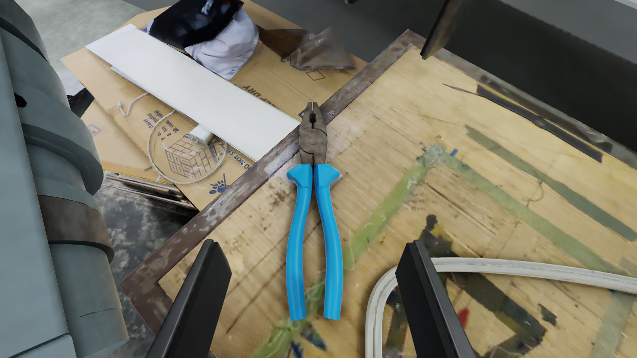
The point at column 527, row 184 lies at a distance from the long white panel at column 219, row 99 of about 22 inches.
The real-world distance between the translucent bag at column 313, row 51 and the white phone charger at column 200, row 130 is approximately 14 inches.
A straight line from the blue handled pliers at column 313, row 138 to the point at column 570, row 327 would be 11 inches long.
